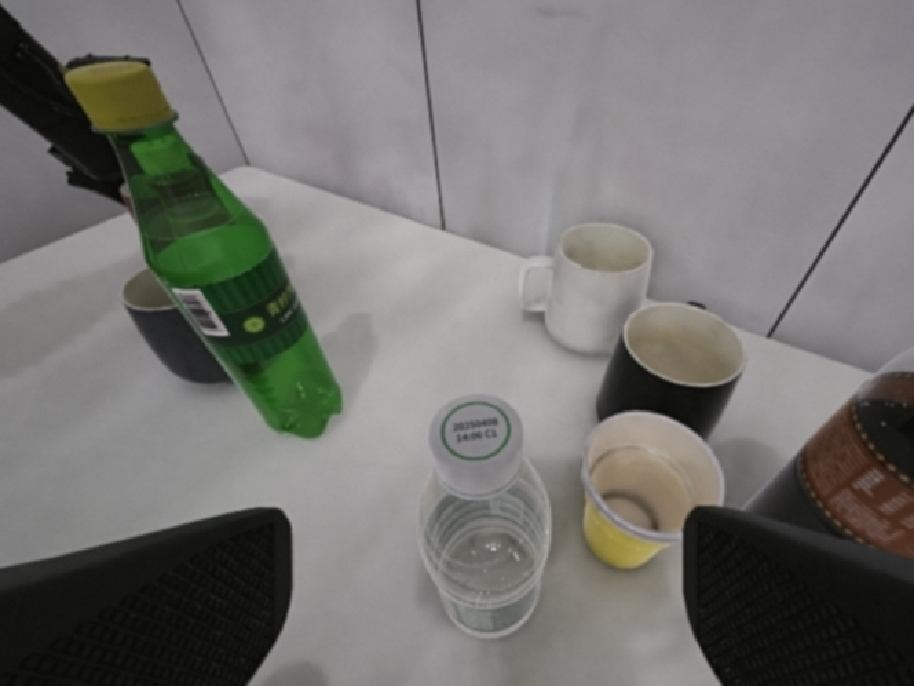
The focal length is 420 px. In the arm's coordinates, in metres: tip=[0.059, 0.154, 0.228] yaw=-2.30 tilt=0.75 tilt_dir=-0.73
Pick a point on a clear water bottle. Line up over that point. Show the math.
Clear water bottle: at (494, 531)
Where the gripper would land: (500, 680)
Offset right in the image: about 0.000 m
Offset up in the image: about 0.028 m
Image right, in the arm's axes = (cos(yaw), sin(yaw)) = (cos(-2.30), sin(-2.30)) = (-0.666, -0.746)
Image up, in the arm's axes = (-sin(yaw), cos(yaw)) = (0.746, -0.666)
Move = offset right * image right + offset up * image up = 0.000 * (-0.666, -0.746) + 0.028 * (0.746, -0.666) = (0.021, -0.019) m
New position = tip + move = (0.059, 0.154) + (0.021, -0.019) = (0.080, 0.135) m
Length of the move = sqrt(0.021^2 + (-0.019)^2) = 0.028 m
Lined up already (within 0.02 m)? 0.028 >= 0.02, so no
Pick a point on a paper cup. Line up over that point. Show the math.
Paper cup: at (649, 459)
Where the gripper would land: (500, 680)
Offset right in the image: about 0.094 m
Offset up in the image: about 0.107 m
Image right, in the arm's axes = (cos(yaw), sin(yaw)) = (cos(-2.30), sin(-2.30)) = (-0.666, -0.746)
Image up, in the arm's axes = (-sin(yaw), cos(yaw)) = (0.746, -0.666)
Move = offset right * image right + offset up * image up = 0.094 * (-0.666, -0.746) + 0.107 * (0.746, -0.666) = (0.017, -0.141) m
New position = tip + move = (0.059, 0.154) + (0.017, -0.141) = (0.076, 0.013) m
Length of the move = sqrt(0.017^2 + (-0.141)^2) = 0.142 m
Lined up already (within 0.02 m)? 0.142 >= 0.02, so no
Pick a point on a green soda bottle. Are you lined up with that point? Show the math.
Green soda bottle: at (190, 254)
Where the gripper would land: (500, 680)
Offset right in the image: about -0.153 m
Offset up in the image: about 0.152 m
Image right, in the arm's axes = (cos(yaw), sin(yaw)) = (cos(-2.30), sin(-2.30)) = (-0.666, -0.746)
Image up, in the arm's axes = (-sin(yaw), cos(yaw)) = (0.746, -0.666)
Move = offset right * image right + offset up * image up = -0.153 * (-0.666, -0.746) + 0.152 * (0.746, -0.666) = (0.215, 0.013) m
New position = tip + move = (0.059, 0.154) + (0.215, 0.013) = (0.274, 0.167) m
Length of the move = sqrt(0.215^2 + 0.013^2) = 0.215 m
Lined up (within 0.02 m)? 0.215 >= 0.02, so no
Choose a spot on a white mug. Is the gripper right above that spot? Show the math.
White mug: at (585, 278)
Where the gripper would land: (500, 680)
Offset right in the image: about 0.069 m
Offset up in the image: about 0.256 m
Image right, in the arm's axes = (cos(yaw), sin(yaw)) = (cos(-2.30), sin(-2.30)) = (-0.666, -0.746)
Image up, in the arm's axes = (-sin(yaw), cos(yaw)) = (0.746, -0.666)
Move = offset right * image right + offset up * image up = 0.069 * (-0.666, -0.746) + 0.256 * (0.746, -0.666) = (0.145, -0.222) m
New position = tip + move = (0.059, 0.154) + (0.145, -0.222) = (0.204, -0.068) m
Length of the move = sqrt(0.145^2 + (-0.222)^2) = 0.265 m
Lined up (within 0.02 m)? 0.265 >= 0.02, so no
